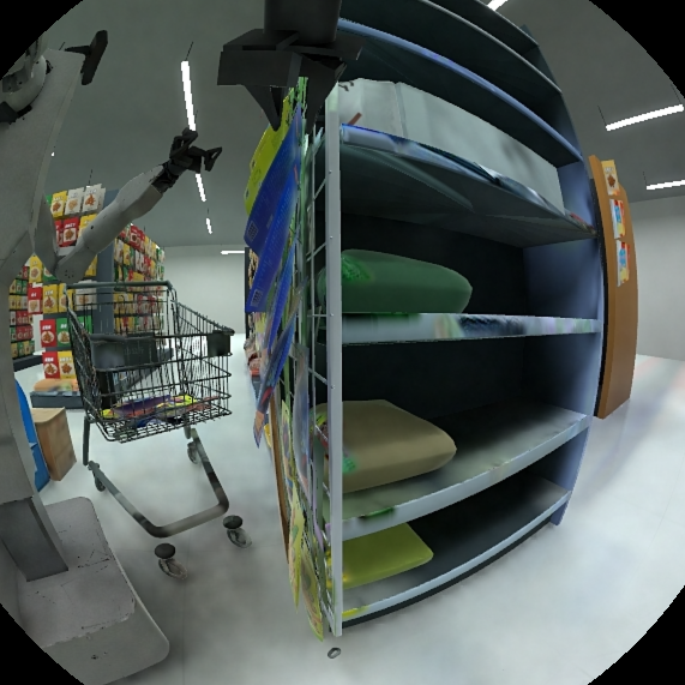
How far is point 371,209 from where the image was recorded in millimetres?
637

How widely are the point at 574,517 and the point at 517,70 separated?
62.24 inches

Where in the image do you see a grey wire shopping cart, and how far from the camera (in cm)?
(145, 358), 98.8 cm

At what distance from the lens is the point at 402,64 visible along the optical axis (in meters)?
0.39

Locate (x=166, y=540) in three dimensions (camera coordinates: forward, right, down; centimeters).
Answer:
(71.8, -60.3, 68.4)

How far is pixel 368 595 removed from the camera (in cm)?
46.4

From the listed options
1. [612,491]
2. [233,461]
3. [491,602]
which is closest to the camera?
[491,602]

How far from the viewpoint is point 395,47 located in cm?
34.1

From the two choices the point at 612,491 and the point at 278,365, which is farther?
the point at 612,491

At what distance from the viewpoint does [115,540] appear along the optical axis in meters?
0.64

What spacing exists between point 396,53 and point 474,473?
0.83 m

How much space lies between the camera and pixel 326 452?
1.360 ft

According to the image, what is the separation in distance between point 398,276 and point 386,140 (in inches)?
7.64

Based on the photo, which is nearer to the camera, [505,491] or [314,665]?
[314,665]

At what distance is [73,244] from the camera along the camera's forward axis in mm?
628

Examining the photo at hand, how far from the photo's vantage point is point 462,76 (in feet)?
1.29

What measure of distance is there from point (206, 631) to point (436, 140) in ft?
3.73

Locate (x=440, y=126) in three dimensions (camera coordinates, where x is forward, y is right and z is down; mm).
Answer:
(372, 164, -354)

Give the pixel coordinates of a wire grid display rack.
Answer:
(335, 508)

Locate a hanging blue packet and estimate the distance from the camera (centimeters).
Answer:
[283,214], 25.1 centimeters
